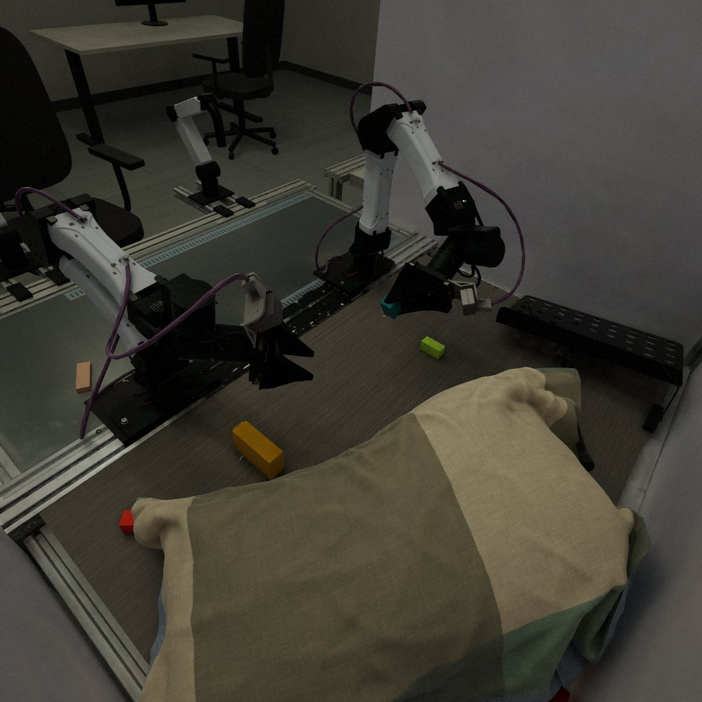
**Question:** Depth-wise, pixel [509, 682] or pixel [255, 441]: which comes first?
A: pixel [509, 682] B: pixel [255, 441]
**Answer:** A

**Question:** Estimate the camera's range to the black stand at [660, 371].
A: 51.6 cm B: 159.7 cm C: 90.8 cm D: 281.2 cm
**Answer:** C

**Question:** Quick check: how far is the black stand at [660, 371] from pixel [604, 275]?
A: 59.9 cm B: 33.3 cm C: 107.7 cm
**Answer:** B

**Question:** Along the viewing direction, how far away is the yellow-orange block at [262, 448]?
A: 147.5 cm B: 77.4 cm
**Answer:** B

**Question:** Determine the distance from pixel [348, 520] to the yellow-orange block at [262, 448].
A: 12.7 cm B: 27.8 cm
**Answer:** B

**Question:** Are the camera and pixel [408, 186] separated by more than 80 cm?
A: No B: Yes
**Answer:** B

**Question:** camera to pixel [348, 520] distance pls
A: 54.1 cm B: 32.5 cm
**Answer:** A

